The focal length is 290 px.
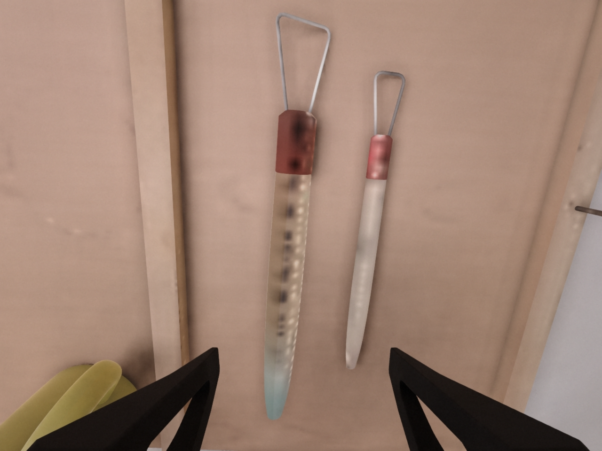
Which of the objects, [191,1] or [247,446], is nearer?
[191,1]

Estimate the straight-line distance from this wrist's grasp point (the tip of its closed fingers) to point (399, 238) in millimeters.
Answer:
111

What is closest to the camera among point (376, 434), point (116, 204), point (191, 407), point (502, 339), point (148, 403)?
point (148, 403)

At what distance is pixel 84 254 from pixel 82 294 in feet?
0.106

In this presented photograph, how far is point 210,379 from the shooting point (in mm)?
127

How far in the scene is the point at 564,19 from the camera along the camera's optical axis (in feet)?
0.566

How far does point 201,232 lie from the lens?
8.10 inches

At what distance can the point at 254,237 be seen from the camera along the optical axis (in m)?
0.207

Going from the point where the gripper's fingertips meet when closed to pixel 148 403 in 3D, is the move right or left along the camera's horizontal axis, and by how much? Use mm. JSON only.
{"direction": "left", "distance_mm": 45}

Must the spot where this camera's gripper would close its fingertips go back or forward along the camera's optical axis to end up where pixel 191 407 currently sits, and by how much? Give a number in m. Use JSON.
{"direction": "back", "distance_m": 0.021}

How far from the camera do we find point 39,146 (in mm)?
190

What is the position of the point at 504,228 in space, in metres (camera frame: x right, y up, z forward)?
(0.145, -0.002, 0.206)

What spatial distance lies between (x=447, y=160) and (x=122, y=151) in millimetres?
215

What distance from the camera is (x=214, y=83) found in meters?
0.181

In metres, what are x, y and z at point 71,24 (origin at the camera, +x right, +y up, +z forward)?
(-0.136, 0.119, 0.172)

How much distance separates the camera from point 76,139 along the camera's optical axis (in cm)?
18.9

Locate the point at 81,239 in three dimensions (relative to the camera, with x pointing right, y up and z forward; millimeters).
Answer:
(-156, -10, 207)

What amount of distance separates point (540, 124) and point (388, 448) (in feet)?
0.934

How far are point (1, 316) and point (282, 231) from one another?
0.230 metres

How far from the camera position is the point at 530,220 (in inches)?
8.06

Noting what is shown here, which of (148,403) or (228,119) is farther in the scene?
(228,119)

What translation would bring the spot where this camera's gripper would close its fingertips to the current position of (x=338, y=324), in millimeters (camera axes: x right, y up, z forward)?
(28, -13, 86)

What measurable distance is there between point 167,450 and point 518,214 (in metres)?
0.242

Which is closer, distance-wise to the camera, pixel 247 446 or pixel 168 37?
pixel 168 37

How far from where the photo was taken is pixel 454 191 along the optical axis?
0.199m

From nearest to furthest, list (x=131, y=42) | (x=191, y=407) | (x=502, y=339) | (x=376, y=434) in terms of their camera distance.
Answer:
(x=191, y=407) < (x=131, y=42) < (x=502, y=339) < (x=376, y=434)

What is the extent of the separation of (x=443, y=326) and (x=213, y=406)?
200 mm
